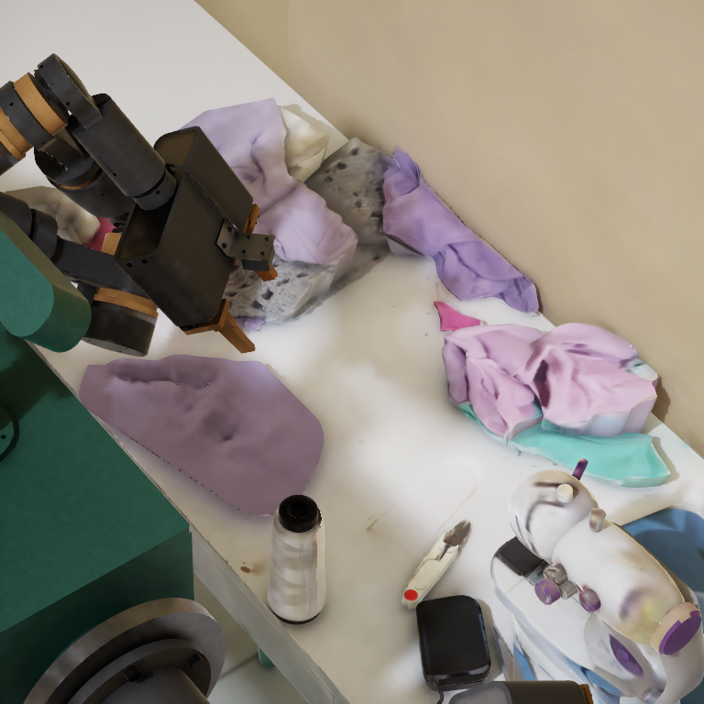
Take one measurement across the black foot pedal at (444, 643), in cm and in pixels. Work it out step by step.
Physical span ~ 6.0 cm
Endpoints: (419, 647), (486, 638)
Apparent span = sqrt((486 - 419)**2 + (647 - 638)**2) = 68 px
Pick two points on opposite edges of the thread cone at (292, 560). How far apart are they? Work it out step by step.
Physical span ~ 4.7 cm
Endpoints: (270, 560), (324, 560)
Apparent span = 324 - 270 = 54 px
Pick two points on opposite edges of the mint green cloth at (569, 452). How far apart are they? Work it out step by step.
Physical span ~ 15.2 cm
Endpoints: (507, 445), (665, 464)
Apparent span = sqrt((665 - 507)**2 + (464 - 445)**2) = 159 px
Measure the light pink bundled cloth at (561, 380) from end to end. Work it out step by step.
Physical span ~ 20.3 cm
Endpoints: (449, 388), (657, 374)
Apparent span = sqrt((657 - 449)**2 + (388 - 374)**2) = 208 px
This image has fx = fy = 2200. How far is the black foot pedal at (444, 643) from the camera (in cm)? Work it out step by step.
Depth = focal length * physical span / apparent span = 2200 * 6.0 / 68 = 194.1 cm
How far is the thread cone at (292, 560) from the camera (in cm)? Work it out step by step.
Depth = focal length * physical span / apparent span = 2200 * 4.7 / 54 = 191.5 cm
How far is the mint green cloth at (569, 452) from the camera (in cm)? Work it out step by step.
Depth = focal length * physical span / apparent span = 2200 * 15.2 / 159 = 210.3 cm
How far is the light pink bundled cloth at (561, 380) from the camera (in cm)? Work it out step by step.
Depth = focal length * physical span / apparent span = 2200 * 20.3 / 208 = 214.7 cm
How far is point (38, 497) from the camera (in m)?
1.519
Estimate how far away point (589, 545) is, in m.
1.800
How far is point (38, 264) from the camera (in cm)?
143.4
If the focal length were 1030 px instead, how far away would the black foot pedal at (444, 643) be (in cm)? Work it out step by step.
Depth = focal length * physical span / apparent span = 1030 * 6.0 / 68 = 90.9 cm
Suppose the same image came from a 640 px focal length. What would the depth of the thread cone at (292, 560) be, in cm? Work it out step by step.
Depth = focal length * physical span / apparent span = 640 * 4.7 / 54 = 55.7 cm
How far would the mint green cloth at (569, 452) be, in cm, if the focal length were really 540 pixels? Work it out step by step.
Depth = focal length * physical span / apparent span = 540 * 15.2 / 159 = 51.6 cm
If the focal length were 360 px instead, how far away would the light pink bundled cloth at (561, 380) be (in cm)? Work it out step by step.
Depth = focal length * physical span / apparent span = 360 * 20.3 / 208 = 35.1 cm
